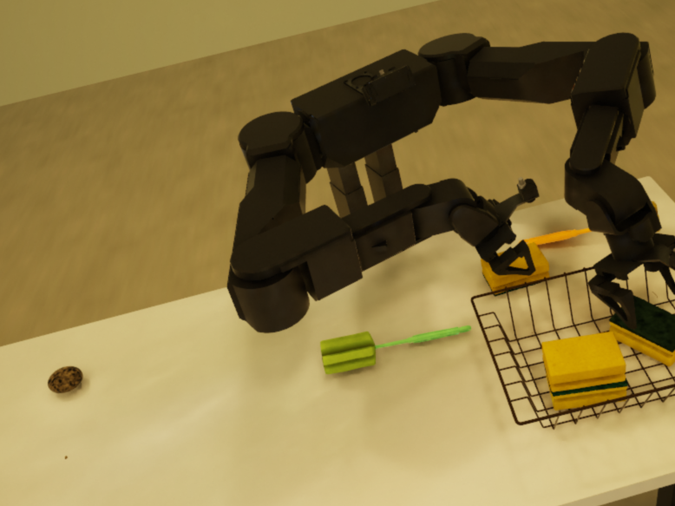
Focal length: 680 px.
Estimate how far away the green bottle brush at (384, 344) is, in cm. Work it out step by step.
Real span ≈ 24.6 cm
Edge pixels: (322, 358), (471, 327)
Apparent span = sqrt((471 - 322)^2 + (358 - 327)^2) = 152 px
Distance from the camera = focal length * real span / apparent span = 680 * 24.6 / 152 = 110.1 cm
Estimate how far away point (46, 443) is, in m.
1.108
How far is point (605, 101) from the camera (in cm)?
101.1
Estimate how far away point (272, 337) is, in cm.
119.6
